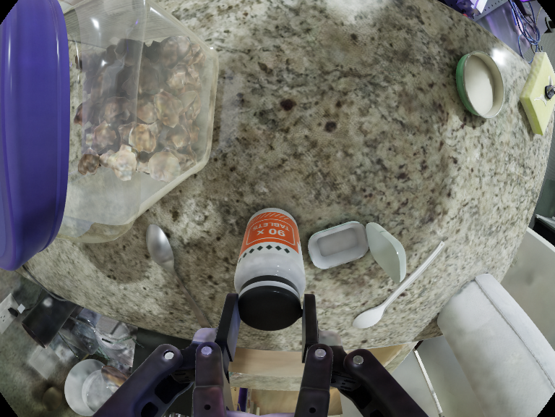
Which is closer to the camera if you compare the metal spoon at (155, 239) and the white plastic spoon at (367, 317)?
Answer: The metal spoon is closer to the camera.
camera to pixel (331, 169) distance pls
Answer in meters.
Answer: The camera is 0.202 meters from pixel (331, 169).
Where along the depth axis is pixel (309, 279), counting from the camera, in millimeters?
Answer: Estimated at 252 millimeters.
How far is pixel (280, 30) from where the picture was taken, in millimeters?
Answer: About 153 millimeters from the camera.
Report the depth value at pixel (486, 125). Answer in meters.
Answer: Somewhere near 0.173 meters.
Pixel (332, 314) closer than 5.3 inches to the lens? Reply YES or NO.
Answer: NO
